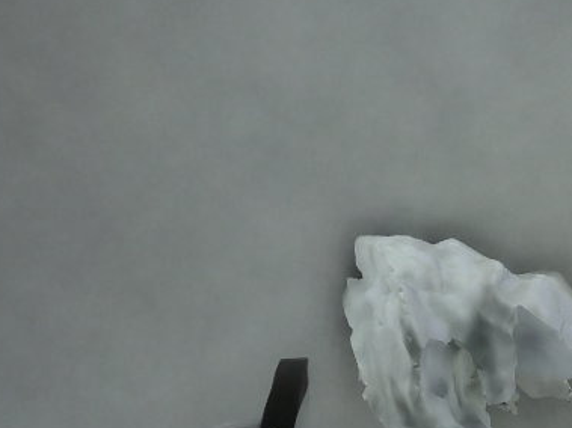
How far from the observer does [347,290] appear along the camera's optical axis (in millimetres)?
187

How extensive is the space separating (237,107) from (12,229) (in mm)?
77

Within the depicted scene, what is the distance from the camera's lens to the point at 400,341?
0.131 meters

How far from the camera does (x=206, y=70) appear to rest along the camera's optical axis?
0.170 metres

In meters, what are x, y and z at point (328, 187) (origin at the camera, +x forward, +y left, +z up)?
(0.178, -0.013, 0.007)

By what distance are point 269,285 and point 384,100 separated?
0.066 metres

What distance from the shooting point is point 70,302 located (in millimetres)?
201

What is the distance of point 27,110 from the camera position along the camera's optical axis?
18.0 centimetres

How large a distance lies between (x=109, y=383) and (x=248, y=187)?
3.40 inches

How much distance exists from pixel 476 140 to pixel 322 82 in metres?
0.045

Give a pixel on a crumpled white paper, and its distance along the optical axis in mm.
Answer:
[403, 315], 130 mm

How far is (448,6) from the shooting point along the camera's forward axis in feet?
0.519

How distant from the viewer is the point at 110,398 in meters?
0.214

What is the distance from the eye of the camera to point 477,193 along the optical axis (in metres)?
0.174

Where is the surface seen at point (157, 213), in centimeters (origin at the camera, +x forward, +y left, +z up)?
(18.7, 3.6, -0.1)
